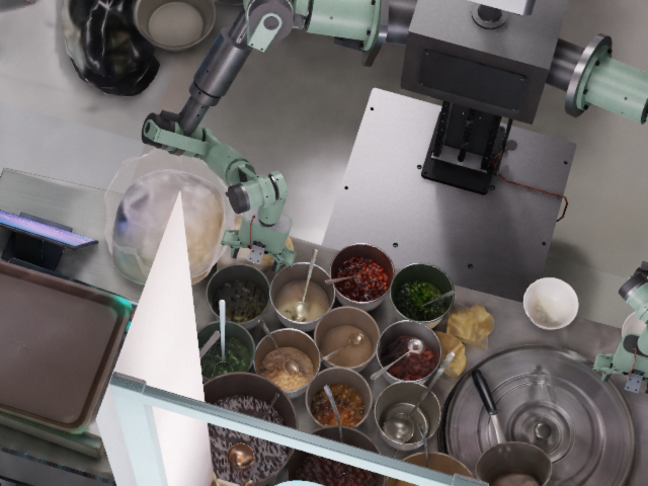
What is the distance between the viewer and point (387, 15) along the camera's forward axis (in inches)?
124.97

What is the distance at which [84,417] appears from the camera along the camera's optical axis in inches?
131.70

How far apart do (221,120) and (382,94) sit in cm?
56.9

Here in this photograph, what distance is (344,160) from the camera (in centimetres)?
457.6

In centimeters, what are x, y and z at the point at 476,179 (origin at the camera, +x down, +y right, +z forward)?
(-15.5, 37.3, 413.6)

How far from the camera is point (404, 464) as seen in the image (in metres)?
1.900

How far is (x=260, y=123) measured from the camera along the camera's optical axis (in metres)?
4.613

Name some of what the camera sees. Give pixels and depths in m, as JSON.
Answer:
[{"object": "metal container", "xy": [517, 457], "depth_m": 3.385}, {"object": "tablet", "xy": [27, 231], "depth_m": 3.452}, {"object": "black rubbish bag", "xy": [107, 68], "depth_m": 4.580}, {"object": "white bowl", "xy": [542, 300], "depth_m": 3.585}]

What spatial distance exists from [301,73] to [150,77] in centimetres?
41.6

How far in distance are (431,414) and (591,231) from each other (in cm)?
122.9

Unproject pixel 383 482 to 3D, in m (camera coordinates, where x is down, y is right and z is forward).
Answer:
(0.470, 0.116, 3.311)

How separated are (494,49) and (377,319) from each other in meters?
0.713

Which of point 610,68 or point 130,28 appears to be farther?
point 130,28

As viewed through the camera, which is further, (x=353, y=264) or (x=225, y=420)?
(x=353, y=264)

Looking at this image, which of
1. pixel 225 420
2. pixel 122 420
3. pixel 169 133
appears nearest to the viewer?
pixel 225 420

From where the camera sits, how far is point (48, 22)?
185.71 inches

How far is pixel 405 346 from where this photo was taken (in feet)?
11.525

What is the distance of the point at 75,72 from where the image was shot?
4.658 meters
